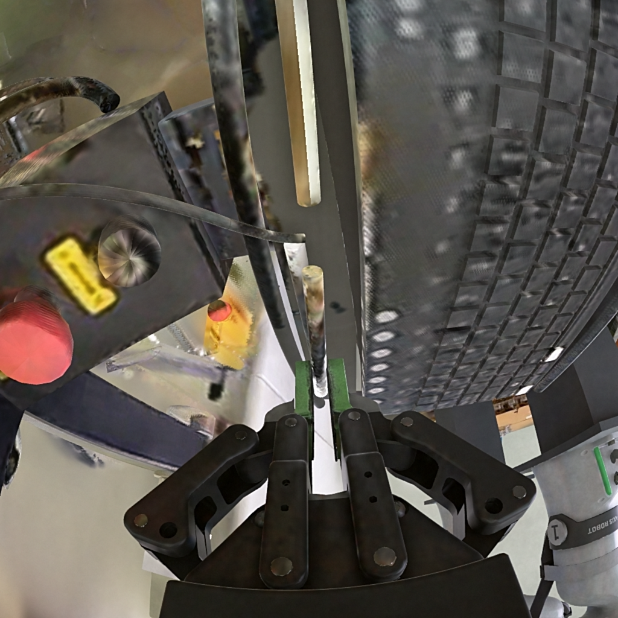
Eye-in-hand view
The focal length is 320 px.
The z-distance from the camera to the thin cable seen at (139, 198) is 8.1 cm.
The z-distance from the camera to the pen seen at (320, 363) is 13.9 cm.
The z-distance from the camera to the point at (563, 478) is 29.3 cm.
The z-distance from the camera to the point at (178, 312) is 16.3 cm.
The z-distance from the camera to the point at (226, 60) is 7.0 cm.
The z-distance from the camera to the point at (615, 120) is 6.0 cm.
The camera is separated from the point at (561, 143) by 7.2 cm.
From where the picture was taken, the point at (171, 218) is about 13.1 cm away.
